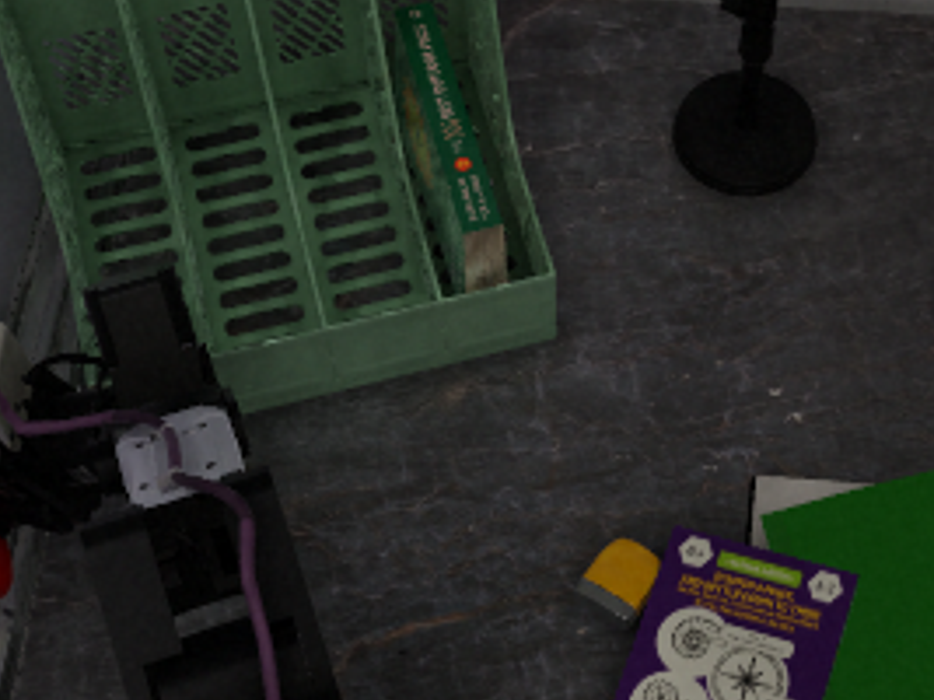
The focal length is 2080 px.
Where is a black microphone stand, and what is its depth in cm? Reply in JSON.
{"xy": [732, 117], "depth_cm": 160.1}
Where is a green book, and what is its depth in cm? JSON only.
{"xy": [449, 169], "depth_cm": 143.3}
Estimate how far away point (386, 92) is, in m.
1.46
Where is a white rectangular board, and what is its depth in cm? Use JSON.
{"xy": [788, 495], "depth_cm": 145.4}
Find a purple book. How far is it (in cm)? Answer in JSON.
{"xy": [767, 617], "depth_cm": 138.0}
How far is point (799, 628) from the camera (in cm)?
137.5
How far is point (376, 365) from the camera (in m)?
1.48
